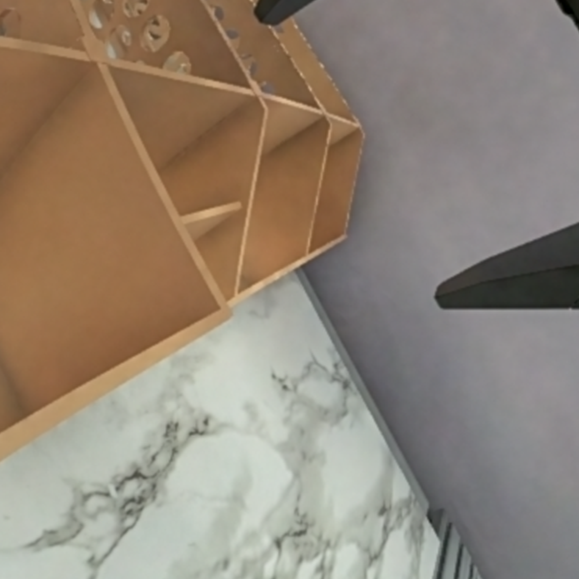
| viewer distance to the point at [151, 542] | 5.8 in. |
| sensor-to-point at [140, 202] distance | 3.6 in. |
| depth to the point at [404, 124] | 13.0 in. |
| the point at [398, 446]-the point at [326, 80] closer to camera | The point at [326, 80]. |
